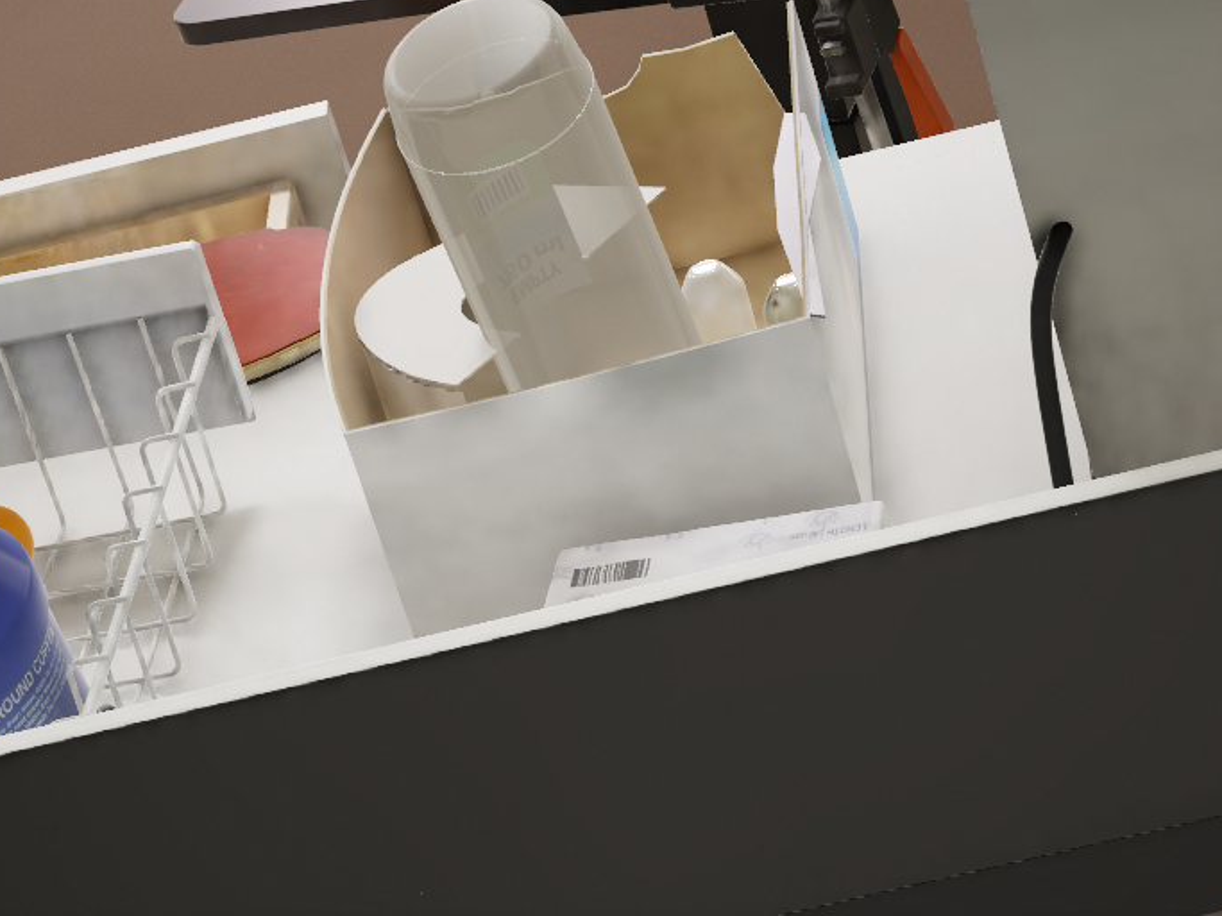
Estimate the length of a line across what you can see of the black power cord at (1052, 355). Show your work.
True size ≈ 10.0 cm
Opposite edges: (1052, 229), (1052, 479)
Apparent size = 479 − 229 = 250 px
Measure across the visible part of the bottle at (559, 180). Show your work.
True size ≈ 8.8 cm
Opposite edges: (436, 230), (626, 154)
Apparent size = √((626 − 436)² + (230 − 154)²) = 205 px
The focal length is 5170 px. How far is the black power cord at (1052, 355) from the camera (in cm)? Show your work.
Depth = focal length × true size ÷ apparent size = 5170 × 10.0 ÷ 250 = 206.8 cm
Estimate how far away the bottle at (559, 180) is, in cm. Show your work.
Depth = focal length × true size ÷ apparent size = 5170 × 8.8 ÷ 205 = 221.9 cm
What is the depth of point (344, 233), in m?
2.394
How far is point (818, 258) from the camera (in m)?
2.270
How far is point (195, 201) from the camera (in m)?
2.916
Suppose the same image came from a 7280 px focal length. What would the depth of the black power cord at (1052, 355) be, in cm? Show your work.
Depth = focal length × true size ÷ apparent size = 7280 × 10.0 ÷ 250 = 291.2 cm
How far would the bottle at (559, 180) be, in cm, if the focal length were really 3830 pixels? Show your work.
Depth = focal length × true size ÷ apparent size = 3830 × 8.8 ÷ 205 = 164.4 cm
